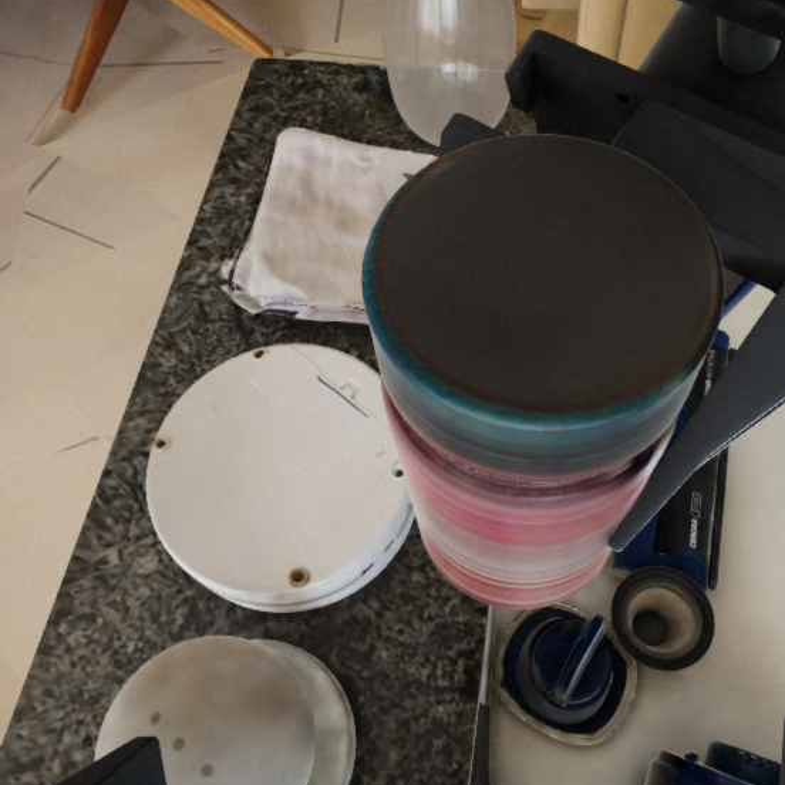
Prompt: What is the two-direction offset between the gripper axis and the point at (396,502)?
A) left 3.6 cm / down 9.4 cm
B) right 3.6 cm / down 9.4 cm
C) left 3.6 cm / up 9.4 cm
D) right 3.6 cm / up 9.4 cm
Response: A) left 3.6 cm / down 9.4 cm

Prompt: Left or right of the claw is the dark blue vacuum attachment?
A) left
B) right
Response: B) right

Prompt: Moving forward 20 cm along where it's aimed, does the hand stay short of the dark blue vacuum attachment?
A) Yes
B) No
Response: A) Yes

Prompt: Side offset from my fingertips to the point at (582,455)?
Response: right 1.9 cm

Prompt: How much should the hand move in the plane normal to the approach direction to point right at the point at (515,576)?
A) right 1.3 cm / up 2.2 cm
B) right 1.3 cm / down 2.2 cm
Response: B) right 1.3 cm / down 2.2 cm

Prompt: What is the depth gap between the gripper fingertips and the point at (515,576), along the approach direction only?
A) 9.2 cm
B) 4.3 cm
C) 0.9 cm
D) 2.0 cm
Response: A) 9.2 cm

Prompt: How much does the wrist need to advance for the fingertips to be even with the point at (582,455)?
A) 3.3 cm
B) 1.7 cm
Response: A) 3.3 cm

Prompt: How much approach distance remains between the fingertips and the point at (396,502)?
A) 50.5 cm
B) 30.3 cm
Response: B) 30.3 cm

